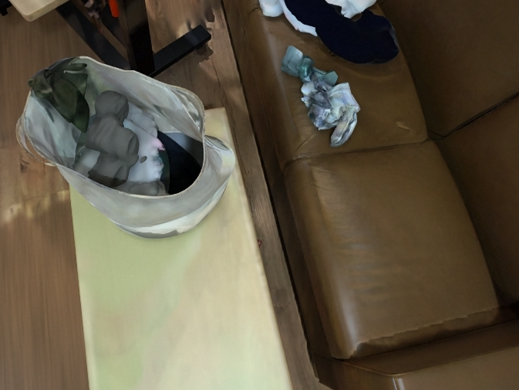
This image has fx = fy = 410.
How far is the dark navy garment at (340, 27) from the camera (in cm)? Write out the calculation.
True size ≈ 40.5 cm
Endpoints: (286, 6), (399, 51)
Apparent size = √((399 − 286)² + (51 − 6)²) = 122 px
Depth = focal length × true size ÷ apparent size = 410 × 40.5 ÷ 122 = 136.1 cm
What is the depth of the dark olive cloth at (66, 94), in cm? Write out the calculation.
True size ≈ 11.0 cm
Endpoints: (55, 108), (84, 73)
Apparent size = √((84 − 55)² + (108 − 73)²) = 45 px
Depth = focal length × true size ÷ apparent size = 410 × 11.0 ÷ 45 = 100.2 cm
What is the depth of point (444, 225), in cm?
121.3
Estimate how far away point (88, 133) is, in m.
1.000
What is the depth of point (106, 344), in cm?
104.3
